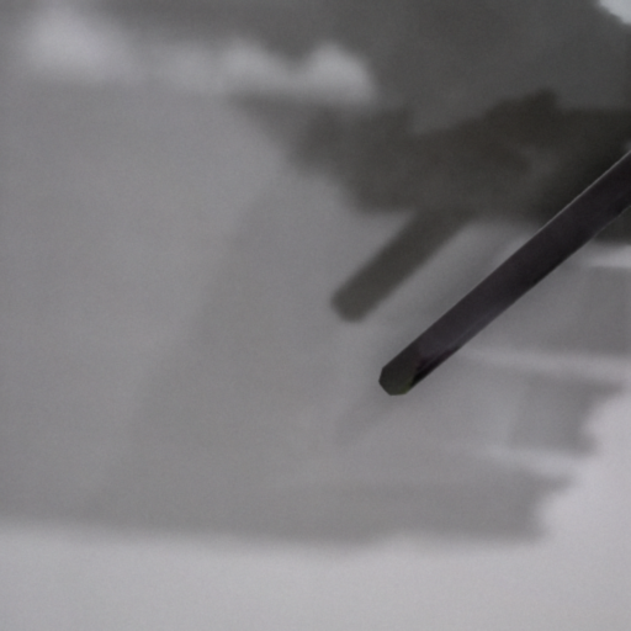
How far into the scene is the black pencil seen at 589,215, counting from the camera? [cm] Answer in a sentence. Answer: Relative to the camera, the black pencil seen at 589,215 sits at a depth of 8.6 centimetres.
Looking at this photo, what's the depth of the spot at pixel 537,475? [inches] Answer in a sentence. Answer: The spot at pixel 537,475 is at a depth of 5.2 inches.
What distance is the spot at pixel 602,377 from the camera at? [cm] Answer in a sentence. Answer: Looking through the camera, the spot at pixel 602,377 is about 12.3 centimetres away.
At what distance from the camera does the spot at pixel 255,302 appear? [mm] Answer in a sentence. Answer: Relative to the camera, the spot at pixel 255,302 sits at a depth of 119 millimetres.
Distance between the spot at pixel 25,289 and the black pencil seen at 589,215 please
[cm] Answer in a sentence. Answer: A string stretched from the spot at pixel 25,289 to the black pencil seen at 589,215 would measure 14.6 centimetres.
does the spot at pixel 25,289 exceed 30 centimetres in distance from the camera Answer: no
